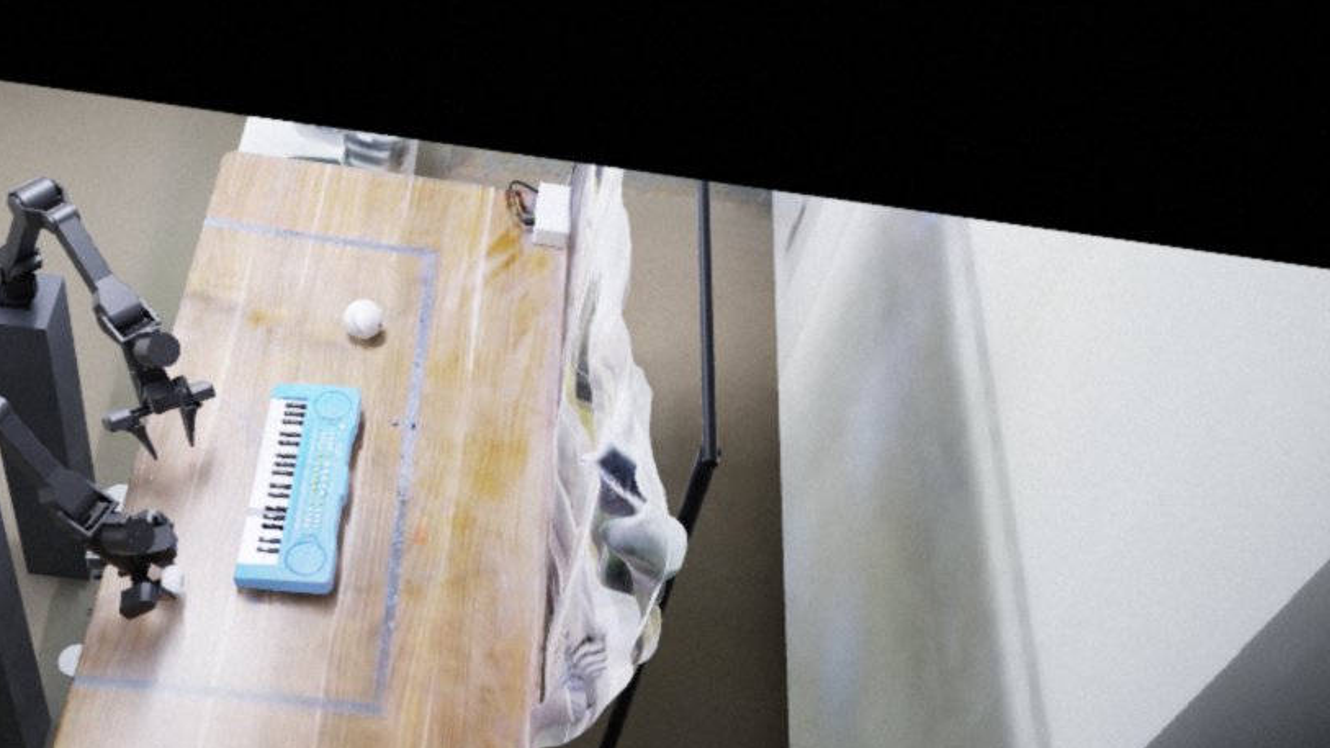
Seen from the camera, the white power outlet box lies at a depth of 3.24 meters.
From where the picture was taken, the blue keyboard is about 2.79 meters away.
The real width of the blue keyboard is about 0.16 meters.
Measured in 3D, the distance from the blue keyboard @ (318, 439) to the white power outlet box @ (558, 208) is 0.78 meters.
